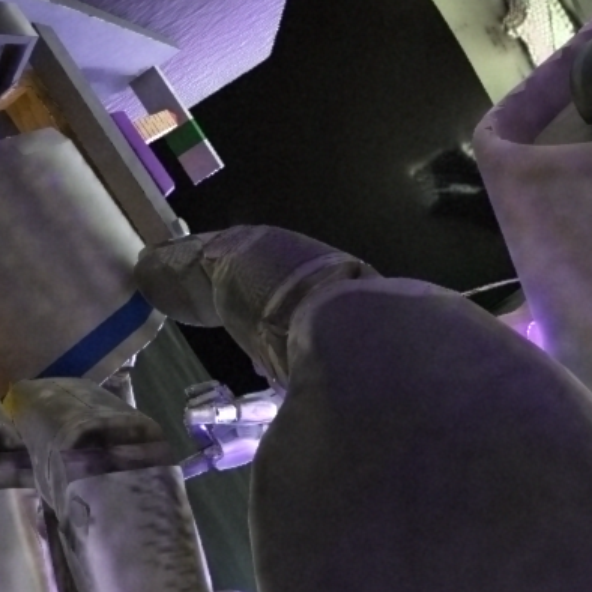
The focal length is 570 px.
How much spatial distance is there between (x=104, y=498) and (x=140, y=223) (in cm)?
15.0

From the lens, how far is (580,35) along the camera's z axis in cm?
25.4

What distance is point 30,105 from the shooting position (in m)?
0.179

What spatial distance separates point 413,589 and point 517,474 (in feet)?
0.042

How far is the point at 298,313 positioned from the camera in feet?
0.252

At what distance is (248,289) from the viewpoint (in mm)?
91

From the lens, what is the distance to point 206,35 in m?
0.397

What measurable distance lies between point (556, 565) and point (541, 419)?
0.013m

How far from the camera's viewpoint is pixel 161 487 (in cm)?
6.3

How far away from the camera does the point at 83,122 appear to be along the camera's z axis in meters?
0.185

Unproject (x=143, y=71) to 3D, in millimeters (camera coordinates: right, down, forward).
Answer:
(-98, -149, 347)

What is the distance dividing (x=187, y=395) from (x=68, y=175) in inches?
22.32

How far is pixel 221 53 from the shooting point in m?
0.497

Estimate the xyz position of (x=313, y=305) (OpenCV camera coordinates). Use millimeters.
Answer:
(2, 1, 76)

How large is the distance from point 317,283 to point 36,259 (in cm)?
5.9

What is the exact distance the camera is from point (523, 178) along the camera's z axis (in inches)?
6.43

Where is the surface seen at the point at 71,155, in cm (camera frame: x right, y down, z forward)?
(-5.3, -3.4, 12.5)
